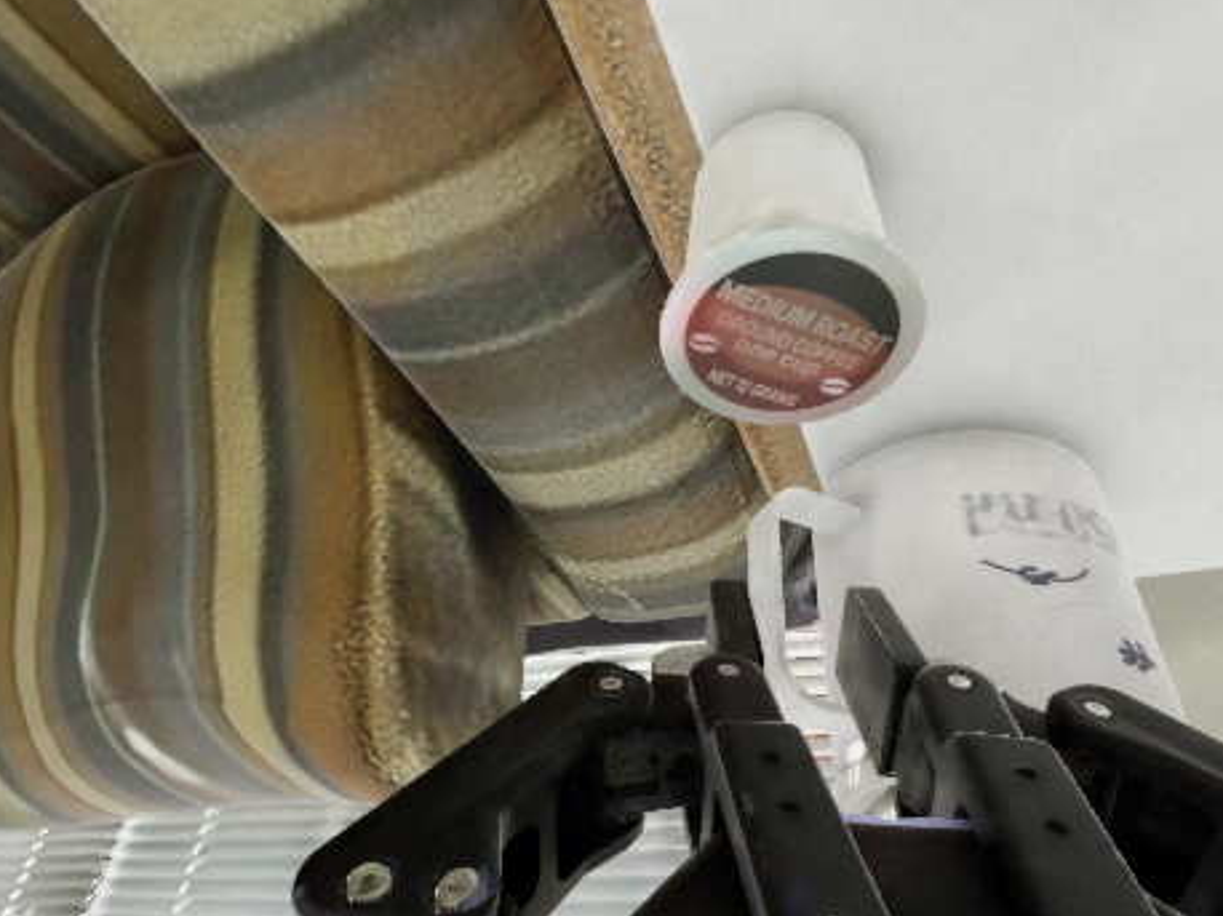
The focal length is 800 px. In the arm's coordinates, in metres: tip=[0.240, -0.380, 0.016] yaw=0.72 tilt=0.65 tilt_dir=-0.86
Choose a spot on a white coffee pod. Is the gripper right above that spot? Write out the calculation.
White coffee pod: at (743, 172)
Going straight down, the gripper lands at: (772, 341)
Gap right in the picture ≈ -0.016 m
Gap up in the picture ≈ 0.062 m
Picture right, in the arm's axes = (cos(yaw), sin(yaw)) = (cos(0.72), sin(0.72)) = (0.752, 0.659)
Picture up, in the arm's axes = (-sin(yaw), cos(yaw)) = (-0.659, 0.752)
Move = gap right × picture right + gap up × picture up = -0.016 × (0.752, 0.659) + 0.062 × (-0.659, 0.752) = (-0.053, 0.036) m
Target = tip + move = (0.240, -0.380) + (-0.053, 0.036) = (0.187, -0.344) m
Distance to move = √((-0.053)² + 0.036²) = 0.064 m
Lined up (within 0.02 m)? 0.064 ≥ 0.02, so no
